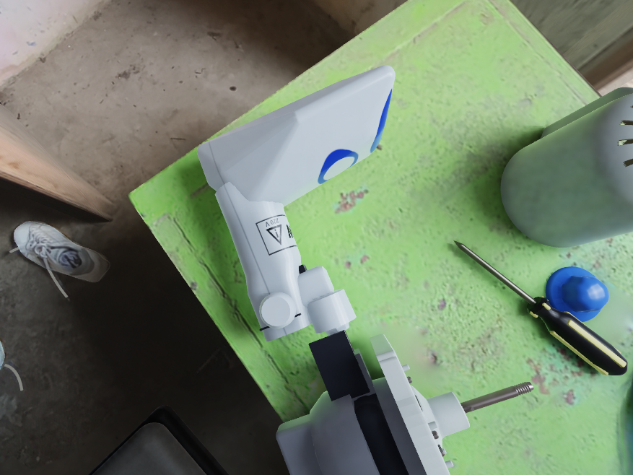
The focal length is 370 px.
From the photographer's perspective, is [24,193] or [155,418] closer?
[24,193]

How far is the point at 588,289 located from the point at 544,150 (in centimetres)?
13.8

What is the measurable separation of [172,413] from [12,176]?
0.607 metres

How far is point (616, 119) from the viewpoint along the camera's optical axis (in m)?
0.315

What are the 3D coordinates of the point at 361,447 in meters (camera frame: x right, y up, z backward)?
(0.030, -0.153, -0.272)

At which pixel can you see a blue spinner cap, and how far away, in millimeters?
(578, 286), 389 millimeters

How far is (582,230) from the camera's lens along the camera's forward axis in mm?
366

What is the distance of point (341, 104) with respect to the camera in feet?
0.931

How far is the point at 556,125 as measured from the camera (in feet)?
1.380

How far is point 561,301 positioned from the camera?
40.1cm

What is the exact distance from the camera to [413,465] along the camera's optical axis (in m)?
0.273

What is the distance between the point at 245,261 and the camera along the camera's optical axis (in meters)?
0.316

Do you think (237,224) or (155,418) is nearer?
(237,224)

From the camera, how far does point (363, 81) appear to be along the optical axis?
28.3 centimetres

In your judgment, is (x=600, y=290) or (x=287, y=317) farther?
(x=600, y=290)

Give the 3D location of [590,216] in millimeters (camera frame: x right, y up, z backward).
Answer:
(225, 17, -345)

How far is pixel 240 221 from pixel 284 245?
44 mm

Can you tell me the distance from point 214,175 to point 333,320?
0.534 feet
